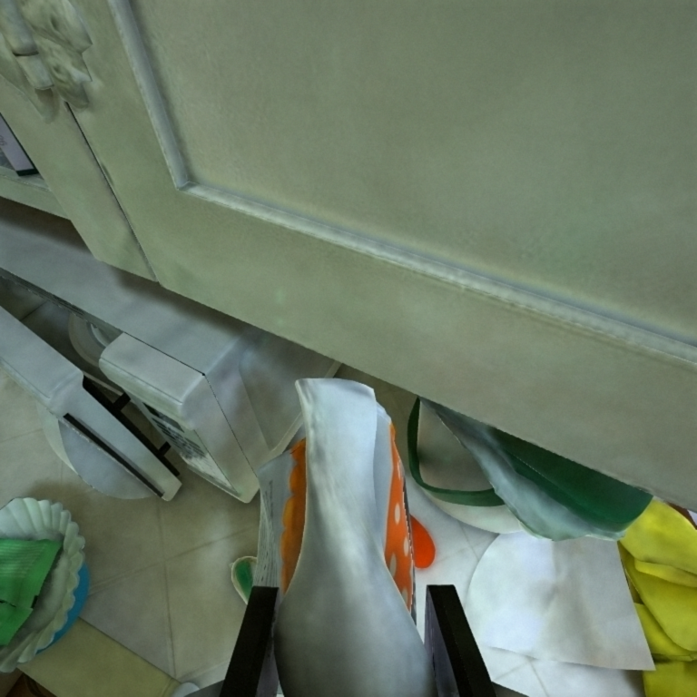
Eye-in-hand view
As seen in the photo, which lies farther from the camera: the crumpled bag near (365, 611) or the spot at pixel (555, 529)?
Answer:
The spot at pixel (555, 529).
the depth at the spot at pixel (600, 307)?
Answer:
0.11 meters.
In this picture, how far from the camera is the spot at pixel (664, 202)?
Answer:
0.09 meters.
In this photo, does the spot at pixel (583, 325) lie less than 0.15 meters from the point the shot was taken from? (Y/N)
Answer:
Y.
I'd like to know the distance between the crumpled bag near (365, 611) and the spot at pixel (340, 397).
Answer:
0.06 meters.
